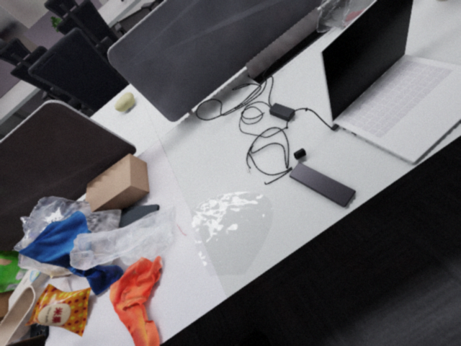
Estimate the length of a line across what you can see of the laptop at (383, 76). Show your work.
True size: about 34.6 cm
Endpoints: (341, 31), (440, 138)
Size in pixels = sqrt((440 - 341)^2 + (138 - 31)^2) = 146 px
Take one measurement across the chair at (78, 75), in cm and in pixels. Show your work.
True size: about 45.9 cm
Endpoints: (61, 92), (102, 54)
Size in pixels = sqrt((102 - 61)^2 + (92 - 54)^2) = 56 px
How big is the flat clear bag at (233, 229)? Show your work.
True size: about 23.1 cm
Endpoints: (229, 193), (240, 274)
Size in pixels = sqrt((240 - 229)^2 + (274 - 193)^2) = 82 px
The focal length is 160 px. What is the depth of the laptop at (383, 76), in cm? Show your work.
Distance = focal length * true size / size in pixels = 160 * 34.6 / 146 = 37.9 cm
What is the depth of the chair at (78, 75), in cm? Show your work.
Distance = focal length * true size / size in pixels = 160 * 45.9 / 56 = 131.1 cm
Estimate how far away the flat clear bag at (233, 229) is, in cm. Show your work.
Distance = focal length * true size / size in pixels = 160 * 23.1 / 82 = 45.1 cm
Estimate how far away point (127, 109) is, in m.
1.014
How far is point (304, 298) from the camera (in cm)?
93.1
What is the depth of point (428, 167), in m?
0.958
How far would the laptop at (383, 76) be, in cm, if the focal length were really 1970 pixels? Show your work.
Distance = focal length * true size / size in pixels = 1970 * 34.6 / 146 = 466.9 cm
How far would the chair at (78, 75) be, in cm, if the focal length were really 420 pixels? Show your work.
Distance = focal length * true size / size in pixels = 420 * 45.9 / 56 = 344.2 cm
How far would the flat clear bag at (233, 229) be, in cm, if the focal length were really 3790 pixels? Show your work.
Distance = focal length * true size / size in pixels = 3790 * 23.1 / 82 = 1067.7 cm
